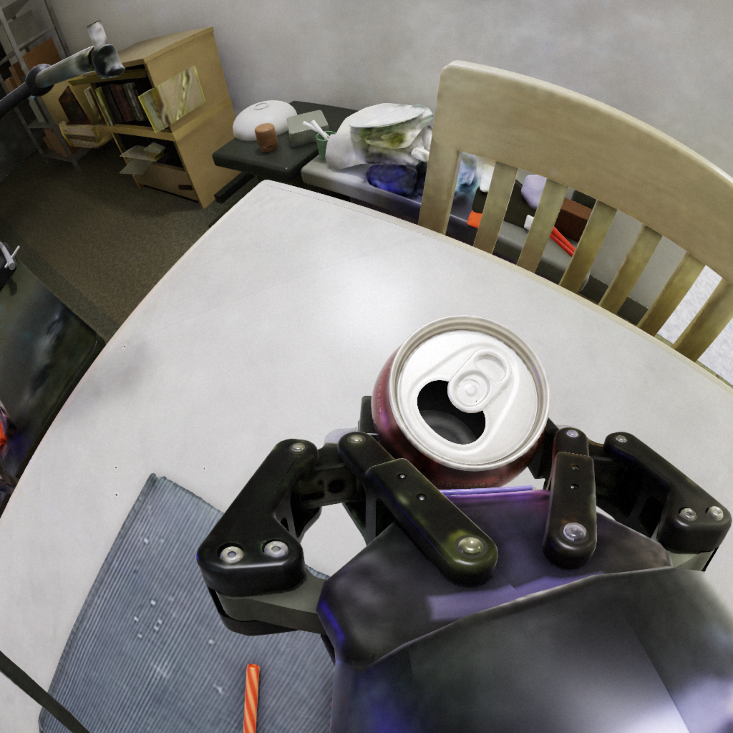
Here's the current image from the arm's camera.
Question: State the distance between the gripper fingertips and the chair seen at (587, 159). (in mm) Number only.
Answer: 327

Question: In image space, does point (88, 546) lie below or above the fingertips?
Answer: below

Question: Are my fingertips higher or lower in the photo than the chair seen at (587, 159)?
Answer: lower

